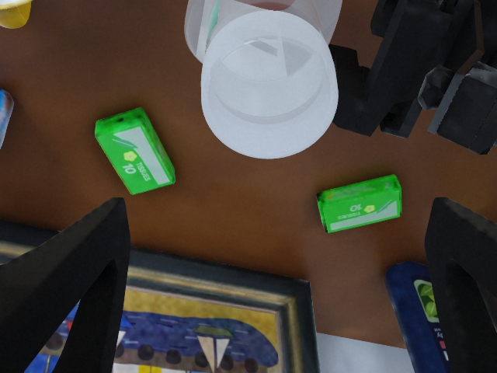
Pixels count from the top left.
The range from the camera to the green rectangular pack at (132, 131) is 49.4 cm.
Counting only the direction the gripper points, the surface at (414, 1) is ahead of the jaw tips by 15.2 cm.
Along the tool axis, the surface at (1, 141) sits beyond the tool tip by 28.4 cm.
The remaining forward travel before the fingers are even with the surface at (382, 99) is 15.2 cm.
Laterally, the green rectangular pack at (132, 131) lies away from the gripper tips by 10.6 cm left.
